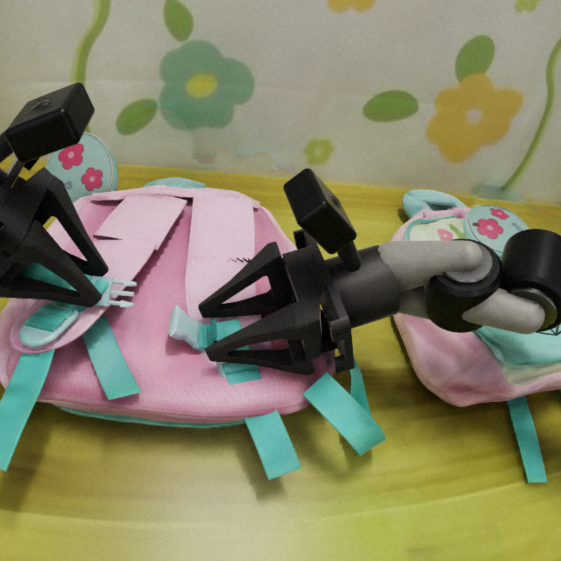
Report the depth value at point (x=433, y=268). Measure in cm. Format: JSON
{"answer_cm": 34.7}
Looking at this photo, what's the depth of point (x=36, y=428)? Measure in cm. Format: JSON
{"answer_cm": 36.1}
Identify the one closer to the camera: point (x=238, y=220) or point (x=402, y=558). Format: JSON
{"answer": "point (x=402, y=558)"}
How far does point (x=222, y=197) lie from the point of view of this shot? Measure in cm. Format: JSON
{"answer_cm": 53.2}
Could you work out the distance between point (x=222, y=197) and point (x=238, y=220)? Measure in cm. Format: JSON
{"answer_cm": 5.1}
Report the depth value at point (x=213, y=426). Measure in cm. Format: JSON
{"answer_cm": 38.5}
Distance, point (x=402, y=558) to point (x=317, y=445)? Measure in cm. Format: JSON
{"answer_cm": 11.8}
